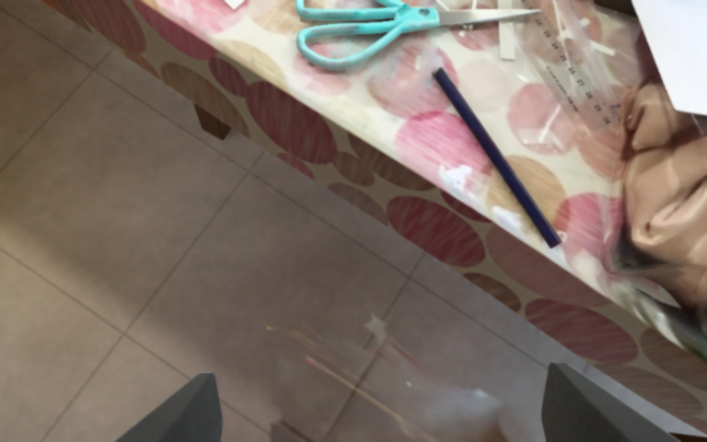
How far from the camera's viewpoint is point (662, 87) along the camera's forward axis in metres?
0.358

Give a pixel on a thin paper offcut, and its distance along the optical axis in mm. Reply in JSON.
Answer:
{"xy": [508, 38], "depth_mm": 393}

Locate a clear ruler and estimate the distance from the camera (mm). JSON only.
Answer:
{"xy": [585, 119], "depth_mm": 381}

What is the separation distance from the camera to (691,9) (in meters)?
0.381

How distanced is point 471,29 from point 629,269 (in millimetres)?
185

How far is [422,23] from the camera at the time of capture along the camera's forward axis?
1.246 ft

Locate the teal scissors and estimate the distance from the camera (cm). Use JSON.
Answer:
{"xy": [402, 16], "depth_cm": 37.9}

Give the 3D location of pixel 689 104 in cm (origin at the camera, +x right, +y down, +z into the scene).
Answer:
(19.2, -6.7, 33.2)

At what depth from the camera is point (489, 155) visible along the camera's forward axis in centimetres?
36.4

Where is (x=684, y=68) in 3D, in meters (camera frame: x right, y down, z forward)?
(0.200, -0.092, 0.350)

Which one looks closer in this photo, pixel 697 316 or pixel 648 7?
pixel 697 316

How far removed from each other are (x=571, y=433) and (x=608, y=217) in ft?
0.974

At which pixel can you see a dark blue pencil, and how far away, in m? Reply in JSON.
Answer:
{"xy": [506, 168], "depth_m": 0.360}

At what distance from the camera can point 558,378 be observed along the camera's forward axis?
4.03 inches

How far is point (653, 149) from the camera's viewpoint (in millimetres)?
354

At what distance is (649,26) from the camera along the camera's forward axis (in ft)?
1.211

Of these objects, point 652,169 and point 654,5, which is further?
point 654,5

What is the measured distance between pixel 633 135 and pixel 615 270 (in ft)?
0.290

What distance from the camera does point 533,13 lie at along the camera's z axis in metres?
0.396

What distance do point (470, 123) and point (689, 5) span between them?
0.170 metres

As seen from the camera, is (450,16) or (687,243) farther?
(450,16)
